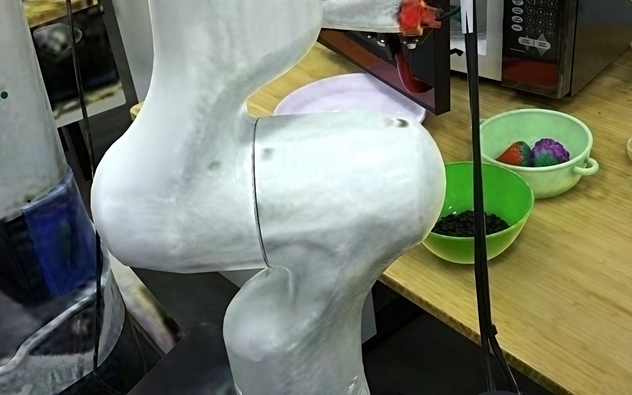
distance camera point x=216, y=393 99.2 centimetres
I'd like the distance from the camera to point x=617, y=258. 98.4 centimetres
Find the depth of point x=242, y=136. 57.0 centimetres
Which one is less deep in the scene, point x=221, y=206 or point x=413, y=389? point x=221, y=206
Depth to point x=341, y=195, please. 55.1 centimetres
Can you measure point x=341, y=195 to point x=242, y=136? 8.0 centimetres
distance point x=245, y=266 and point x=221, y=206 5.9 centimetres
